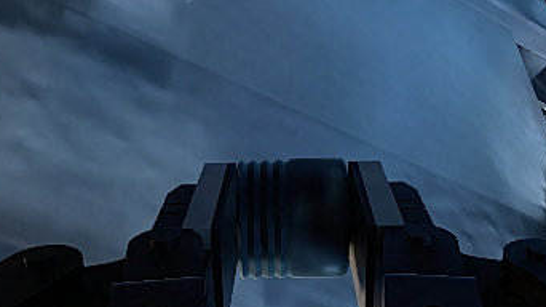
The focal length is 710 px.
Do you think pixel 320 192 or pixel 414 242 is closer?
pixel 414 242

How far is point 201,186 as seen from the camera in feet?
0.46

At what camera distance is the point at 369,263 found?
0.405 feet

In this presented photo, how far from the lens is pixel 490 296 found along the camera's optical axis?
10.6cm

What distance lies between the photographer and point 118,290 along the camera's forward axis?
9.1 centimetres

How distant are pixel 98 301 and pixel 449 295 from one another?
0.174 ft

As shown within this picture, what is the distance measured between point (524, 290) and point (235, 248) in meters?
0.07

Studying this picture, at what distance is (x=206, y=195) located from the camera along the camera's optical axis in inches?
5.34

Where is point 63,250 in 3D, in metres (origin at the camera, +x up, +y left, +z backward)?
(-0.015, 0.033, -0.113)

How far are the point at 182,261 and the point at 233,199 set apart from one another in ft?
0.14

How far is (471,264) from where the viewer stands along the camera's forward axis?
11.5 centimetres

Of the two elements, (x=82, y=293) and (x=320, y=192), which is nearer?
(x=82, y=293)

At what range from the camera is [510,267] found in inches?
4.16

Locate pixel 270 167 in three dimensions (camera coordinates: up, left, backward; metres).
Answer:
(-0.003, 0.000, -0.162)

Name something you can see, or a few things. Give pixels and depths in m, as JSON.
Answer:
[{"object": "metal sleeve", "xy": [294, 192], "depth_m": 0.156}]

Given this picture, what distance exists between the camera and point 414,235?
0.11m
